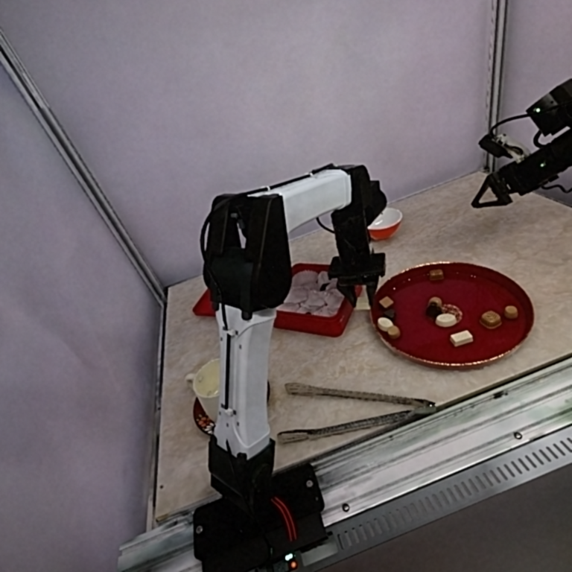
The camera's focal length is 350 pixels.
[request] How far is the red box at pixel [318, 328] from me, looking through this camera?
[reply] 77.0 cm
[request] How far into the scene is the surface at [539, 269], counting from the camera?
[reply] 76.1 cm
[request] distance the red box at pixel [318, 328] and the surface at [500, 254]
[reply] 47.3 cm
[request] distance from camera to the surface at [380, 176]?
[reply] 116.0 cm
